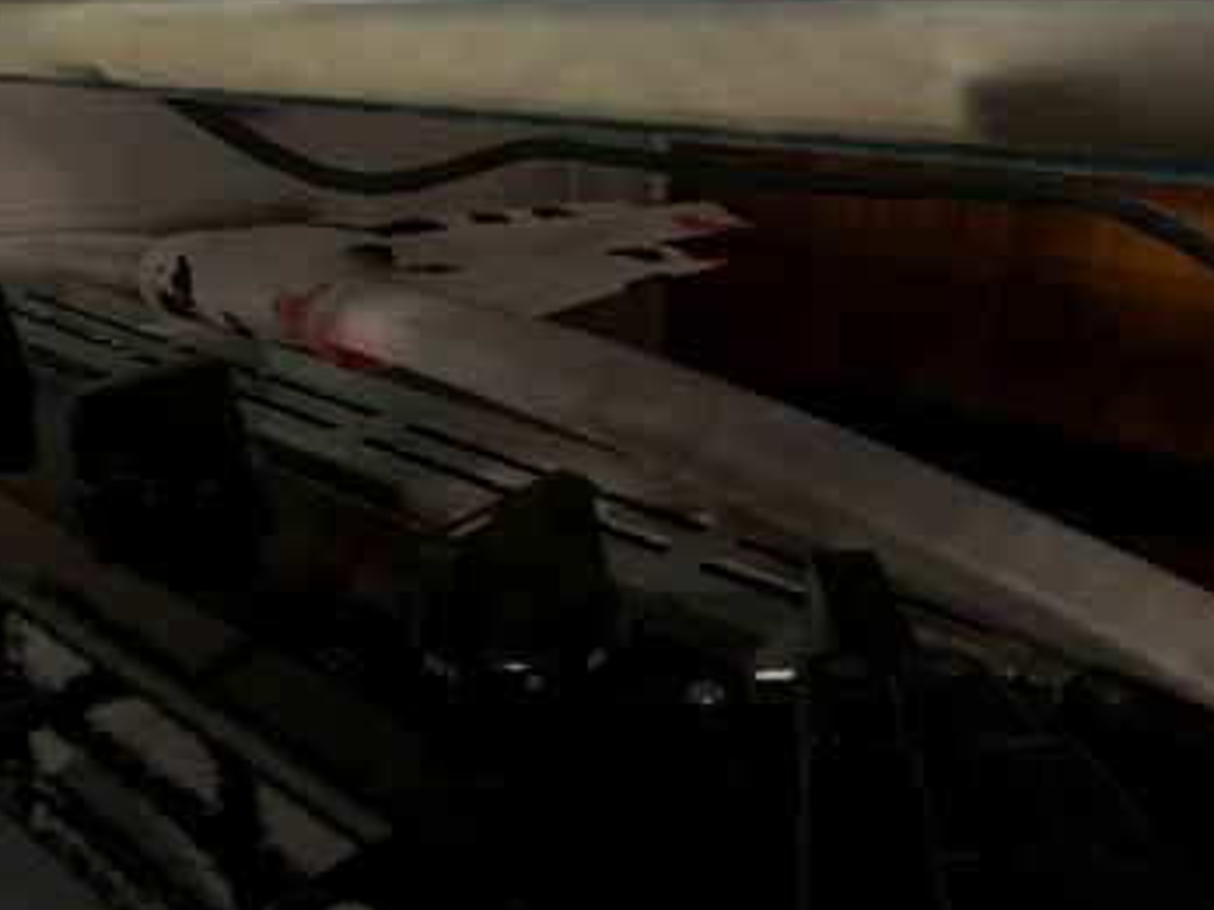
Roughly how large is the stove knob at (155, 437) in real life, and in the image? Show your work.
Actual size ≈ 4.9 cm
Edges: (137, 367), (177, 520)
Apparent size = √((177 − 137)² + (520 − 367)²) = 158 px
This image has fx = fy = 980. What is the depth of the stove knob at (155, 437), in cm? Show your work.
Depth = focal length × actual size / apparent size = 980 × 4.9 / 158 = 30.4 cm
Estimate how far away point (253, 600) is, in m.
0.259
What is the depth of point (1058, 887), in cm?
8.4
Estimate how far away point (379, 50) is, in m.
0.139
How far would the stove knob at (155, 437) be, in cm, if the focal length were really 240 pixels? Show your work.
Depth = focal length × actual size / apparent size = 240 × 4.9 / 158 = 7.4 cm
